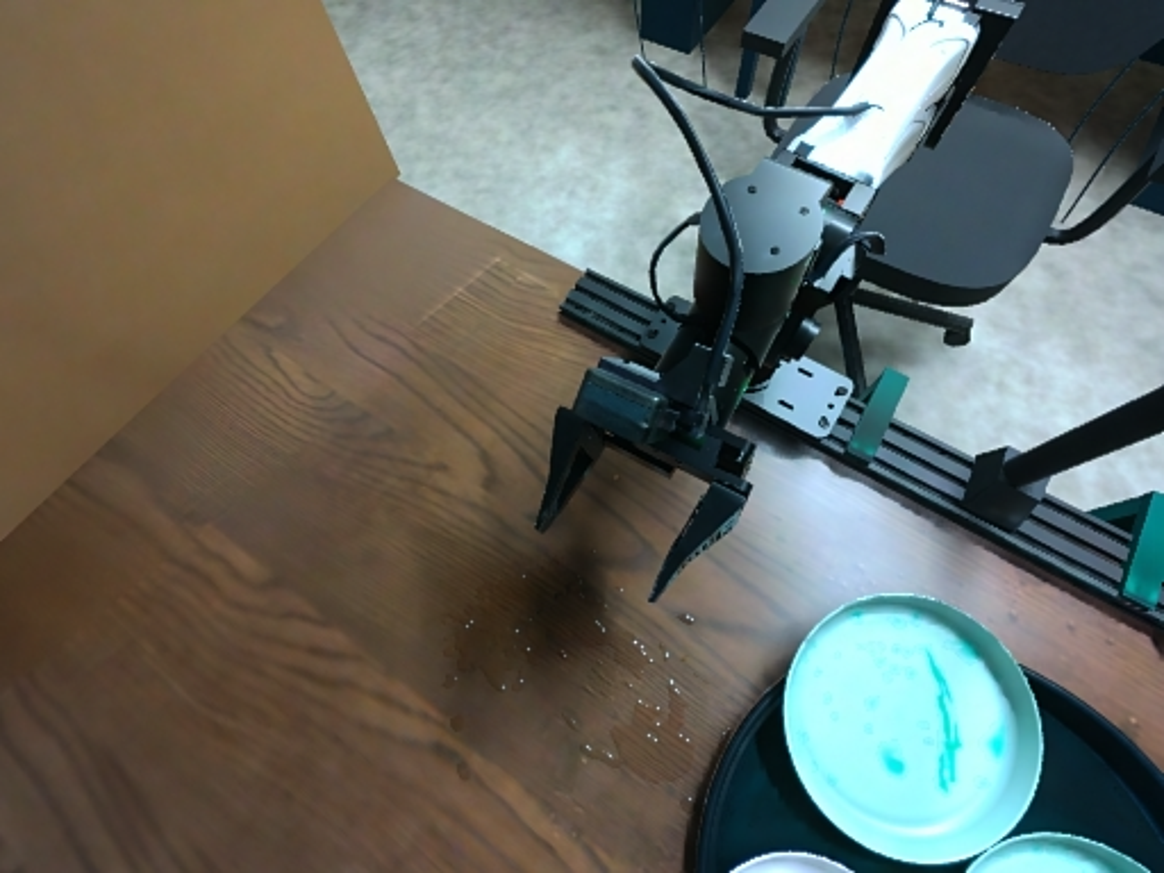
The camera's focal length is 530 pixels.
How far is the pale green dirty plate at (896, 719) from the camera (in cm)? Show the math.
Physical size ≈ 18.7 cm
Edge pixels: (825, 815), (1000, 641)
Size in the image = √((1000 − 825)² + (815 − 641)²) = 247 px
Distance from the camera = focal length × physical size / size in the image = 530 × 18.7 / 247 = 40.1 cm
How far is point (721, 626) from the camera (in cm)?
46.5
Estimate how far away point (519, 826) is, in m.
0.42
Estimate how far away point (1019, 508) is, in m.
0.44
